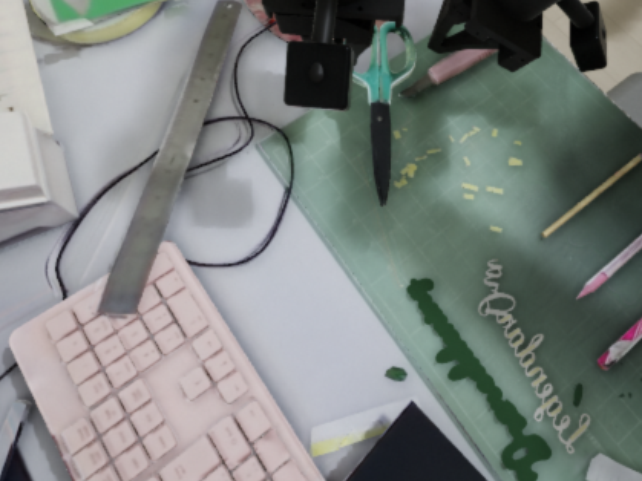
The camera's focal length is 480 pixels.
### distance from the green cutting mat at pixel (573, 134) to the spot at (65, 376)?
463 mm

### distance from the spot at (134, 368) to the steel ruler at pixel (212, 45)?
304 mm

### distance from the spot at (376, 236) to the spot at (336, 48)?
175 mm

### distance from the spot at (129, 288) to the spot at (417, 311)?
228 mm

### Find which of the steel ruler at pixel (212, 45) and the green cutting mat at pixel (573, 134) lies farther from the camera.
The steel ruler

### 150 mm: is the spot at (336, 48) farther than that from the camera?
Yes

